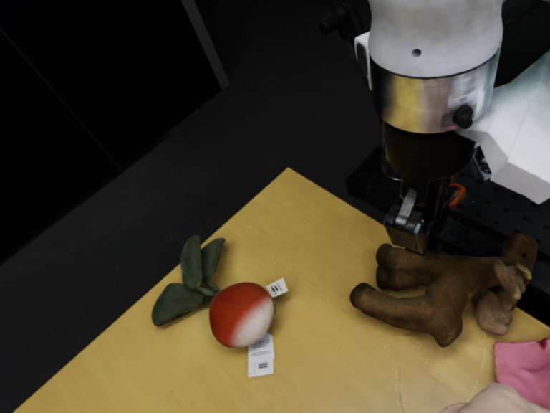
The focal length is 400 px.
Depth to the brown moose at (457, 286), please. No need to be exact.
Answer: 0.4 m
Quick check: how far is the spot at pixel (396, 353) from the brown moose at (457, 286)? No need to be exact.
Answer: 0.1 m
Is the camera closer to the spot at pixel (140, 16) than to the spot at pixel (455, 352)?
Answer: No
